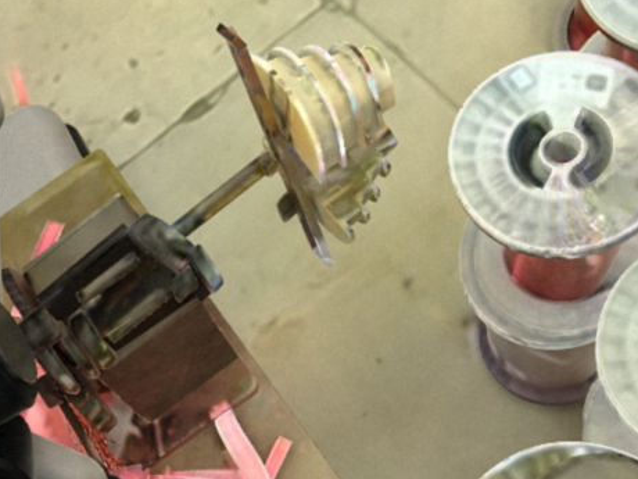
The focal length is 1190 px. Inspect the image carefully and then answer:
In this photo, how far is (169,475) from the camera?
80.9 cm

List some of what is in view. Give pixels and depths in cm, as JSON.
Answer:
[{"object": "wire spool", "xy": [541, 368], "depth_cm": 137.9}]

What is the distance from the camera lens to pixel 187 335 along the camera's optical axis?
75.8 cm

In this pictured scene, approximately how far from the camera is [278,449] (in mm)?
799

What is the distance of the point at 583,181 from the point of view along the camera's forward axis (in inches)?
42.37

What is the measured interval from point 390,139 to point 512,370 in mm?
713

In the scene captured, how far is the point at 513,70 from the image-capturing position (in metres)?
1.121

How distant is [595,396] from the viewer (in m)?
1.193

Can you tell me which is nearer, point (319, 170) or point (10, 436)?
point (10, 436)

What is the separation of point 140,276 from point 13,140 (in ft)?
2.818

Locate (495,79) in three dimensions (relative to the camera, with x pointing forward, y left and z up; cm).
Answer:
(112.0, -16.3, 14.7)

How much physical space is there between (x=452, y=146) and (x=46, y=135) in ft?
2.069

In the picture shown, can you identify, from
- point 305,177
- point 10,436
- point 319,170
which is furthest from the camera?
point 305,177

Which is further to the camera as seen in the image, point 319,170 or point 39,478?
point 319,170

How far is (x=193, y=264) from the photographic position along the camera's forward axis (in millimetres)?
707

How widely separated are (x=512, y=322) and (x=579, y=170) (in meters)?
0.238

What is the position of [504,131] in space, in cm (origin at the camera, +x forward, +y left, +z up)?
(109.8, -16.7, 9.8)

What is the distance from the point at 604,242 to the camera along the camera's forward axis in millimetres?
1032
